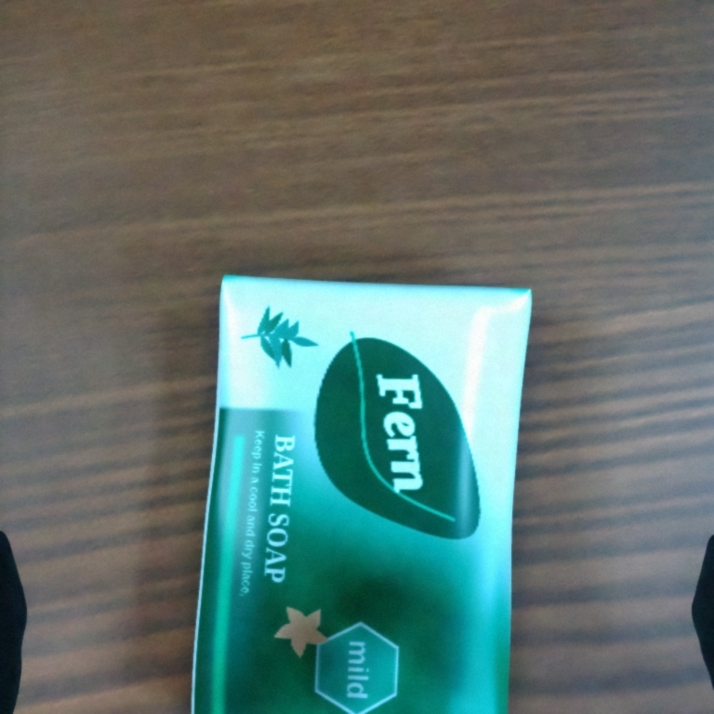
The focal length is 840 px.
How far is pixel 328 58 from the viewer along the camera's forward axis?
17.9cm

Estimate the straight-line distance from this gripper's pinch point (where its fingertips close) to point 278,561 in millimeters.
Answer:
41

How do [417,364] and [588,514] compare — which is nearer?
[417,364]

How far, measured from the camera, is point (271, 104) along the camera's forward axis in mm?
178

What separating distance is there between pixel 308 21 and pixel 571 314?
0.275 ft

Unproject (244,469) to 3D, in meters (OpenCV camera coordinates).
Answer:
(-0.019, 0.019, 0.143)

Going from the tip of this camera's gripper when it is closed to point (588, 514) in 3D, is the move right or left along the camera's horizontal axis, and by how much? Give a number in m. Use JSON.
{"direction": "right", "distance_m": 0.046}

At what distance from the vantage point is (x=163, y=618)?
0.168 metres

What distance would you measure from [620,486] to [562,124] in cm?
7.7

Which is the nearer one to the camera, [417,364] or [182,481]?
[417,364]

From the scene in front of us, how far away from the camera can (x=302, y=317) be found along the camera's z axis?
0.146 m

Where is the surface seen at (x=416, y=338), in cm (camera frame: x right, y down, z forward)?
(1.0, -0.3, 14.5)

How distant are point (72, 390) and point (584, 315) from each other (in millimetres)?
107

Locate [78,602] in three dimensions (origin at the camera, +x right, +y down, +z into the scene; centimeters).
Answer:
(-5.6, 4.9, 16.8)

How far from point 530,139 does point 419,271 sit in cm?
3.7

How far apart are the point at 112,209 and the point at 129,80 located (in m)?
0.028

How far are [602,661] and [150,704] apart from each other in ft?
0.296

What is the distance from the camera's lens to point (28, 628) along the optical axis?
0.550ft

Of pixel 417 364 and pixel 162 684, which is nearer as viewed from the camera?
pixel 417 364

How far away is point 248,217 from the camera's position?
0.176 meters

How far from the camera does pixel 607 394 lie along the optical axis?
0.564 feet

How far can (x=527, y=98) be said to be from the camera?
178 mm

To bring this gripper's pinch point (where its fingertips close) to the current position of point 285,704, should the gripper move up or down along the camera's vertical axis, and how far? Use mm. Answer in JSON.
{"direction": "down", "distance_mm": 31}

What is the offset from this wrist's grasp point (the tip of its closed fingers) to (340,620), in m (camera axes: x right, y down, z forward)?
(-0.003, 0.017, 0.037)

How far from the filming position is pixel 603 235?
17.5 centimetres
